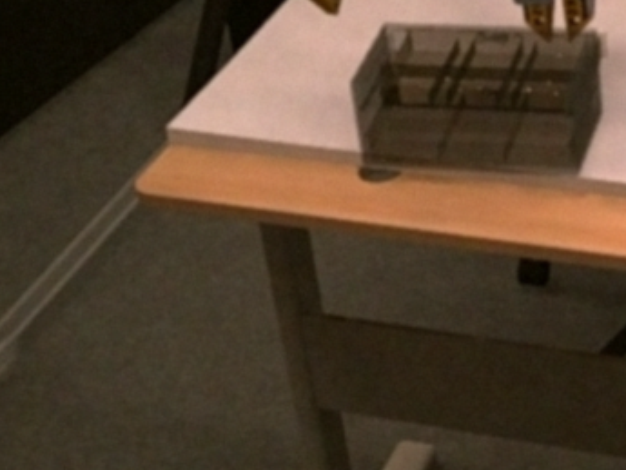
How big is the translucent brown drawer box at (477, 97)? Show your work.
Real size ≈ 26.6 cm
Endpoints: (350, 92), (602, 103)
Apparent size = sqrt((602 - 350)^2 + (103 - 92)^2) = 252 px
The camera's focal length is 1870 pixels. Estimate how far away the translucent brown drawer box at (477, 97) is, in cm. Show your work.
Depth = focal length * real size / apparent size = 1870 * 26.6 / 252 = 197.4 cm
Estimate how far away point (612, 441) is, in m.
2.149
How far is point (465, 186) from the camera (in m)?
1.961
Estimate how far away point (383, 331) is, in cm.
217.3
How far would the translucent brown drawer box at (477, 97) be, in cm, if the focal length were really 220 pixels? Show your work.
Depth = focal length * real size / apparent size = 220 * 26.6 / 252 = 23.2 cm
